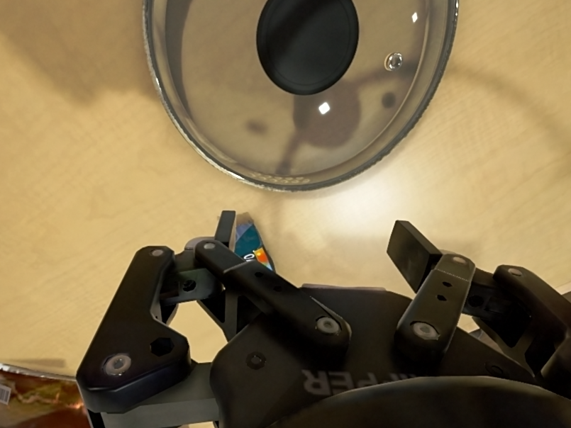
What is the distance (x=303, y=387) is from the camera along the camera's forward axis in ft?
0.213

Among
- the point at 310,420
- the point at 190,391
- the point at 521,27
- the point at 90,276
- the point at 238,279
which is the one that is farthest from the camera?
the point at 90,276

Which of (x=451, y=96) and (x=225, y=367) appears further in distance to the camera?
(x=451, y=96)

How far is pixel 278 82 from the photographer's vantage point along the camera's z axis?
16.3cm

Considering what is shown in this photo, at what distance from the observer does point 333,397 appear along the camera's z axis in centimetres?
4.4

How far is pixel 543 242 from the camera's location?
12.71 inches

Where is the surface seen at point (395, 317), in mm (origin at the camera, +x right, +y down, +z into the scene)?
(33, 32, 91)

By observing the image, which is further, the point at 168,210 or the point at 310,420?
the point at 168,210

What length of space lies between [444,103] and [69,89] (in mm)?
309

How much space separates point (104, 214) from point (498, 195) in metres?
0.383

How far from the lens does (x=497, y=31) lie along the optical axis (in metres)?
0.237

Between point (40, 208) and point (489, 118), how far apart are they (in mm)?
421

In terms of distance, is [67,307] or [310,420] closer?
[310,420]

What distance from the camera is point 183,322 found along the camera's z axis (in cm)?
34.0

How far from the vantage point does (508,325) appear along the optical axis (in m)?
0.123

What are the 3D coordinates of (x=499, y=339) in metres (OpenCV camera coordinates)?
(0.080, 0.048, 0.116)

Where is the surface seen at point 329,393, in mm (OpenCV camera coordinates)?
(9, 41, 64)

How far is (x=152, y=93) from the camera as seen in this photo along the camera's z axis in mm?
233

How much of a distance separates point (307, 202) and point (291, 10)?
16.4 centimetres

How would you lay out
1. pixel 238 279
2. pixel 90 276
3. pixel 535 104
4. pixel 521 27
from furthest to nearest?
pixel 90 276, pixel 535 104, pixel 521 27, pixel 238 279

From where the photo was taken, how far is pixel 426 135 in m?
0.266

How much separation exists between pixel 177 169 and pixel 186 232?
6.6 cm

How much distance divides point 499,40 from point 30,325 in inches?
21.91
